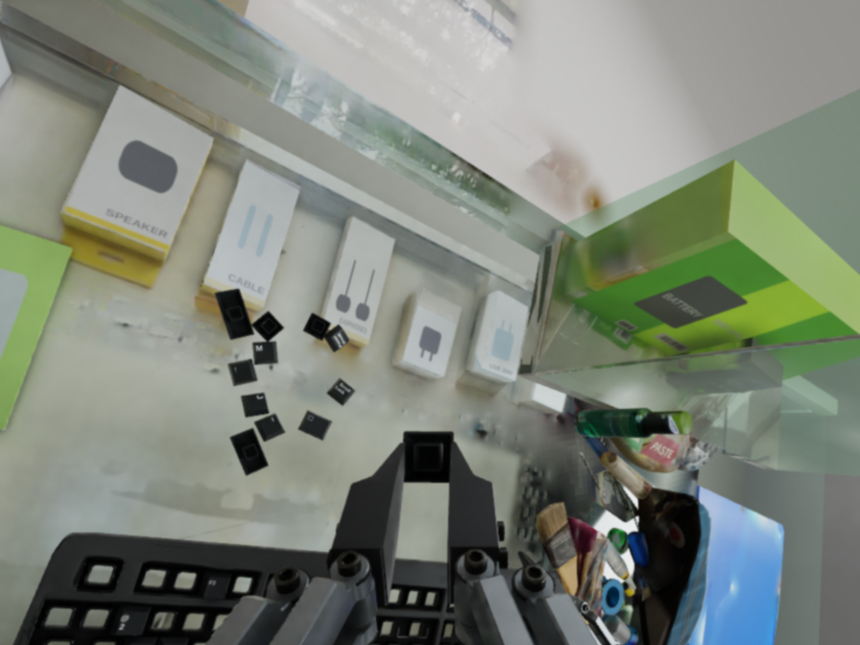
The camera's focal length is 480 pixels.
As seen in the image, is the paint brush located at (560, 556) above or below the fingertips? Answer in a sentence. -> In the image, the paint brush located at (560, 556) is below the fingertips.
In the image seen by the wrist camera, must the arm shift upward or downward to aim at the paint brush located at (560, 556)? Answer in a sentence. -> Judging by the wrist camera, the tool tip reaches alignment with the paint brush by moving down.
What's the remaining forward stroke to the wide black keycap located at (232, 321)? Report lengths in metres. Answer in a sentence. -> To be level with the wide black keycap located at (232, 321), the gripper must still advance 0.203 m.
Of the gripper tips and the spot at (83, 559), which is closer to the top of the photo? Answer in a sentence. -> The gripper tips are closer to the top edge than the spot at (83, 559).
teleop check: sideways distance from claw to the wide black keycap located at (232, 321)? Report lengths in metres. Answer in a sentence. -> Lining my fingers up with the wide black keycap located at (232, 321) takes a sideways move of 0.161 m to the left.
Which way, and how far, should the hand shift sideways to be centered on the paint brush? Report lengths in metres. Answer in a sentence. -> In the left-right direction, the paint brush is displaced from the claw by 0.125 m to the right.
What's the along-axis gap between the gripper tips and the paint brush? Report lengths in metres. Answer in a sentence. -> To be level with the paint brush, the gripper must still advance 0.238 m.
